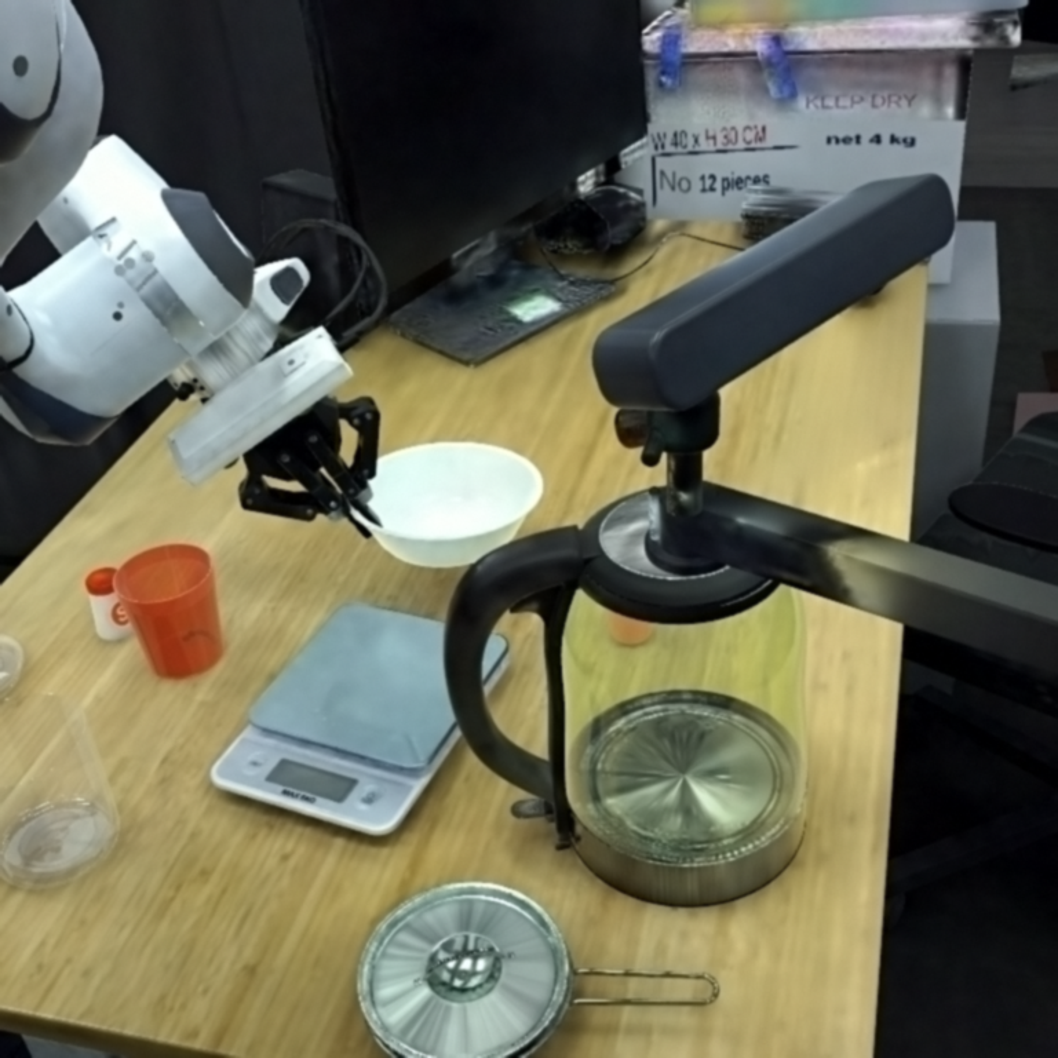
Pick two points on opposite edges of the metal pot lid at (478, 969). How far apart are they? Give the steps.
Real size ≈ 12.1 cm
Endpoints: (358, 969), (568, 969)
Size in pixels = 568 − 358 = 210 px
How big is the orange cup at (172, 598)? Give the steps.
Real size ≈ 10.6 cm
Endpoints: (152, 548), (202, 673)
Size in pixels = √((202 − 152)² + (673 − 548)²) = 135 px
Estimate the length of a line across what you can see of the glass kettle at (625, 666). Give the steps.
Real size ≈ 25.0 cm
Endpoints: (625, 495), (625, 894)
Size in pixels = 894 − 495 = 399 px
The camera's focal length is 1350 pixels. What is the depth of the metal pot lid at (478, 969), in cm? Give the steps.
Depth = focal length × real size / size in pixels = 1350 × 12.1 / 210 = 77.8 cm
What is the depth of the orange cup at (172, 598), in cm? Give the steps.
Depth = focal length × real size / size in pixels = 1350 × 10.6 / 135 = 106.0 cm
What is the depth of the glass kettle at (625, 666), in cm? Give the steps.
Depth = focal length × real size / size in pixels = 1350 × 25.0 / 399 = 84.6 cm
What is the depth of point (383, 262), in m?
1.264
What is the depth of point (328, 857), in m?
0.888
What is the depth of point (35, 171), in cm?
62.8
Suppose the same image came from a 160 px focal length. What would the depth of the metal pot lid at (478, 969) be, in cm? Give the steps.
Depth = focal length × real size / size in pixels = 160 × 12.1 / 210 = 9.2 cm
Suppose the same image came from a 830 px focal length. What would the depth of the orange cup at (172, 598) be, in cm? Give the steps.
Depth = focal length × real size / size in pixels = 830 × 10.6 / 135 = 65.2 cm
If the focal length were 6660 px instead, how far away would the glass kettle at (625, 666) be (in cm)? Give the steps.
Depth = focal length × real size / size in pixels = 6660 × 25.0 / 399 = 417.3 cm
